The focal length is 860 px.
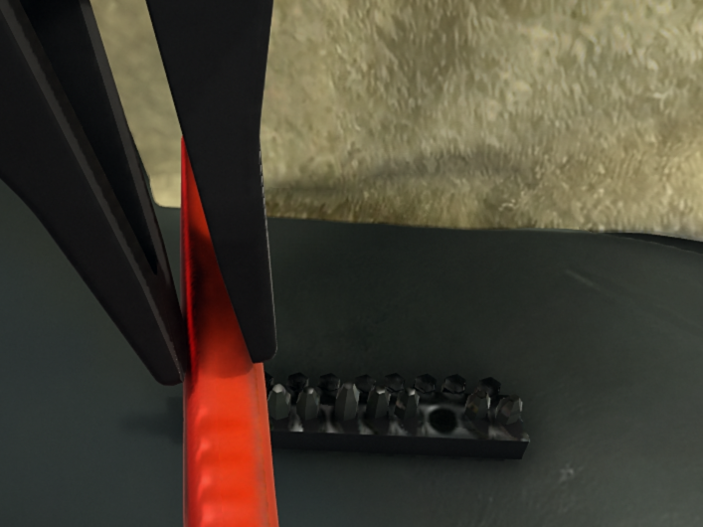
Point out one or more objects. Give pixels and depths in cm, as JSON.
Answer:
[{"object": "black screwdriver bit strip", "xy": [338, 429], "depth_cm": 22.0}]

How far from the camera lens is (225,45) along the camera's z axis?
0.089 meters

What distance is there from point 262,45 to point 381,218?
195 mm

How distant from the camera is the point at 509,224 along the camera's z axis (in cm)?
28.5

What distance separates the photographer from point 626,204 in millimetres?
279

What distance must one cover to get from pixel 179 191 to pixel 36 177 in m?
0.196

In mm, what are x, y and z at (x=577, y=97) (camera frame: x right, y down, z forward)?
(69, -51, 280)

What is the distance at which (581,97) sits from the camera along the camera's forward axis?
0.918 ft

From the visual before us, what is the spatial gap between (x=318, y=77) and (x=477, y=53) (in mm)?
47

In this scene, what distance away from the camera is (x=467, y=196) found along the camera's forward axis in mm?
292

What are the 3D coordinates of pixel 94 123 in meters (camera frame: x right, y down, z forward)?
(-0.037, -0.020, 0.123)

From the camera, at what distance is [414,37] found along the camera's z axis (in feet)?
0.854

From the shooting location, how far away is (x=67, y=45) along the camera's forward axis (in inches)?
4.87

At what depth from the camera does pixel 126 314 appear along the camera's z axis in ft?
0.352
